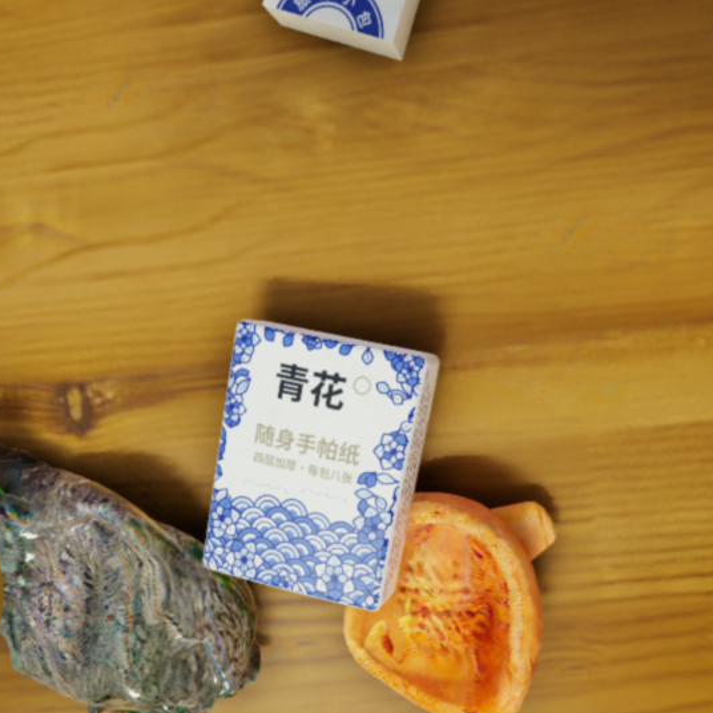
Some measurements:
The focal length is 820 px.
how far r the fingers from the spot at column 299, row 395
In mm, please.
That's about 98 millimeters.

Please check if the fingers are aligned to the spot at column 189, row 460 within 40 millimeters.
no

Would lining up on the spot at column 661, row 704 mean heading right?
yes

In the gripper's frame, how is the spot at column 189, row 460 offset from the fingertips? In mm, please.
Shift 48 millimeters left, 48 millimeters down and 112 millimeters forward.

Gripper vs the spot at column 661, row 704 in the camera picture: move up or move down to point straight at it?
The answer is down.

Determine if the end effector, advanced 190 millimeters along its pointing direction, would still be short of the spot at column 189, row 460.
no

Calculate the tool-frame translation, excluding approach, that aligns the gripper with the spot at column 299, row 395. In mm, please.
In the end effector's frame, pointing the fingers straight at the spot at column 299, row 395 calls for a shift of 17 millimeters left and 23 millimeters down.

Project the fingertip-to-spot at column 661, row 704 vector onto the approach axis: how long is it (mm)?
Still 92 millimeters.

